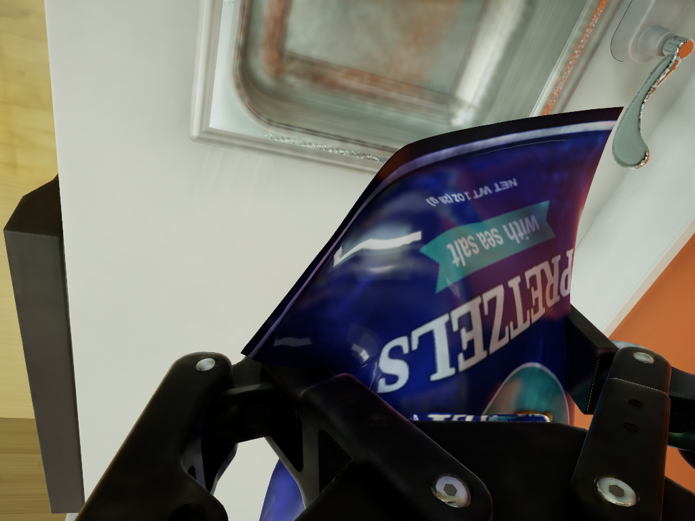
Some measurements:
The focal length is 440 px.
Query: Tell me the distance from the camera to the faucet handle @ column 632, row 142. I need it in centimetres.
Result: 39.9
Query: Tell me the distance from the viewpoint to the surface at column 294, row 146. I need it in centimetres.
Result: 43.9
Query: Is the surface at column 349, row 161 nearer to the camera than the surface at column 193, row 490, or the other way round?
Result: surface at column 193, row 490
